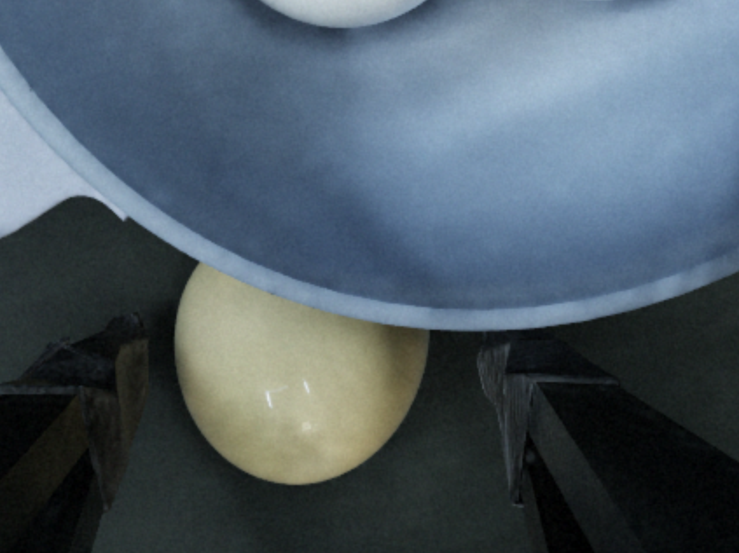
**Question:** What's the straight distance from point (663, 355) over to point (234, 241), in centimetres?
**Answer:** Roughly 9.3 centimetres in a straight line.

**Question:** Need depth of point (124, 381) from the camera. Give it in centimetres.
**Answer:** I'd estimate 14.9 centimetres.

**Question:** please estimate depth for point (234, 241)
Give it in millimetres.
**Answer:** That's 111 millimetres.

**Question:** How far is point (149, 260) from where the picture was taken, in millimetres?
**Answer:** It's 164 millimetres away.

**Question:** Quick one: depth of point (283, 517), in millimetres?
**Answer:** 182 millimetres, roughly.

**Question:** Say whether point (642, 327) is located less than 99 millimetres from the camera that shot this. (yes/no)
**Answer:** No

